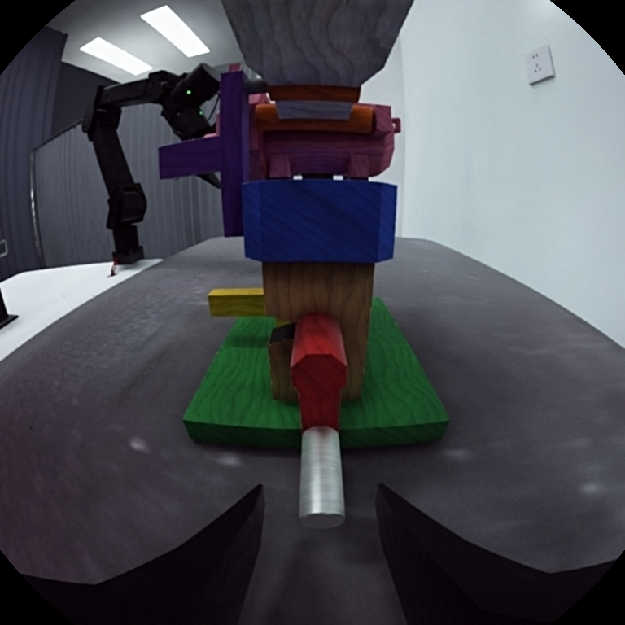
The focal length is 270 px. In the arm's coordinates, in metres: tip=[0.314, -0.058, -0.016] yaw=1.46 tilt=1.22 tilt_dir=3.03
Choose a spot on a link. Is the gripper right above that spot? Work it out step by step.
Link: pixel (219, 154)
Going straight down, the gripper lands at: (320, 505)
Gap right in the image ≈ -0.038 m
Gap up in the image ≈ 0.059 m
Image right, in the arm's axes = (cos(yaw), sin(yaw)) = (cos(1.46), sin(1.46)) = (0.111, 0.994)
Image up, in the arm's axes = (-sin(yaw), cos(yaw)) = (-0.994, 0.111)
Move = gap right * image right + gap up * image up = -0.038 * (0.111, 0.994) + 0.059 * (-0.994, 0.111) = (-0.063, -0.031) m
Target = tip + move = (0.314, -0.058) + (-0.063, -0.031) = (0.251, -0.089) m
Distance to move = sqrt((-0.063)^2 + (-0.031)^2) = 0.070 m
Lined up (within 0.02 m)? 0.070 >= 0.02, so no
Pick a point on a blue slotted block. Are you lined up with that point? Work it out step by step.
Blue slotted block: pixel (336, 225)
Going straight down, the gripper lands at: (320, 505)
Gap right in the image ≈ 0.005 m
Gap up in the image ≈ 0.048 m
Image right, in the arm's axes = (cos(yaw), sin(yaw)) = (cos(1.46), sin(1.46)) = (0.111, 0.994)
Image up, in the arm's axes = (-sin(yaw), cos(yaw)) = (-0.994, 0.111)
Move = gap right * image right + gap up * image up = 0.005 * (0.111, 0.994) + 0.048 * (-0.994, 0.111) = (-0.047, 0.010) m
Target = tip + move = (0.314, -0.058) + (-0.047, 0.010) = (0.267, -0.048) m
Distance to move = sqrt((-0.047)^2 + 0.010^2) = 0.048 m
Lined up (within 0.02 m)? 0.048 >= 0.02, so no
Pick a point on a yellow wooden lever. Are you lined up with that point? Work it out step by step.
Yellow wooden lever: pixel (229, 300)
Going straight down, the gripper lands at: (320, 505)
Gap right in the image ≈ -0.057 m
Gap up in the image ≈ 0.116 m
Image right, in the arm's axes = (cos(yaw), sin(yaw)) = (cos(1.46), sin(1.46)) = (0.111, 0.994)
Image up, in the arm's axes = (-sin(yaw), cos(yaw)) = (-0.994, 0.111)
Move = gap right * image right + gap up * image up = -0.057 * (0.111, 0.994) + 0.116 * (-0.994, 0.111) = (-0.122, -0.044) m
Target = tip + move = (0.314, -0.058) + (-0.122, -0.044) = (0.192, -0.102) m
Distance to move = sqrt((-0.122)^2 + (-0.044)^2) = 0.130 m
Lined up (within 0.02 m)? 0.130 >= 0.02, so no
